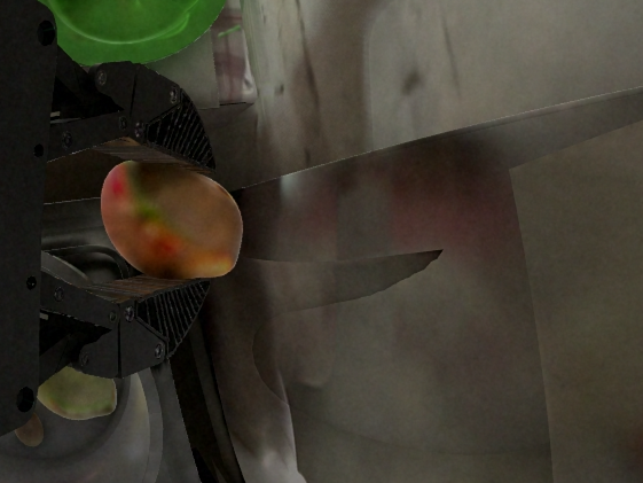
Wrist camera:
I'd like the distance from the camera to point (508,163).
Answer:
14.6 cm
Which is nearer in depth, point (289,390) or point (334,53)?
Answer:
point (289,390)
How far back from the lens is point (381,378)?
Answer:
21.6 cm
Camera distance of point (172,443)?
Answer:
35.6 cm
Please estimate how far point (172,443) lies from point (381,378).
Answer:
24.2 cm
